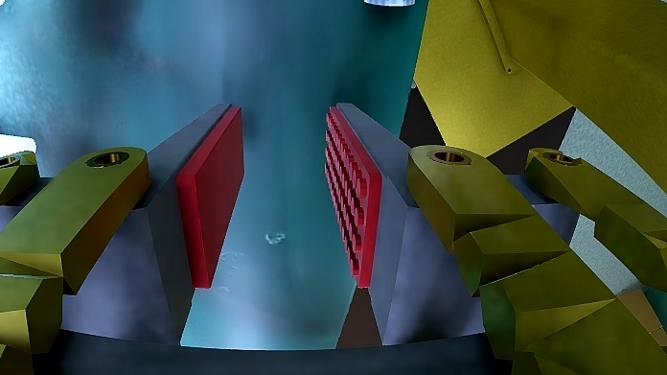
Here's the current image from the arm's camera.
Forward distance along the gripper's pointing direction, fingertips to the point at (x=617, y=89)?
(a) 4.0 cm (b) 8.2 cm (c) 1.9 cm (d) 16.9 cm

d

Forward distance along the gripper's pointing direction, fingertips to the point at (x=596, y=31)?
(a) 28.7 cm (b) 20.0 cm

b

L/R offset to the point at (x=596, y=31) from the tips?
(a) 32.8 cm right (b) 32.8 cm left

a

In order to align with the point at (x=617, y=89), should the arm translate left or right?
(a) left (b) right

b

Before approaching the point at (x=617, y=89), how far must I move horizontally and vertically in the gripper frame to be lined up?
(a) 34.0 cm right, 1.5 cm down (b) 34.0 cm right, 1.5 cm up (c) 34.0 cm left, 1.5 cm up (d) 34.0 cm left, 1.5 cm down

b

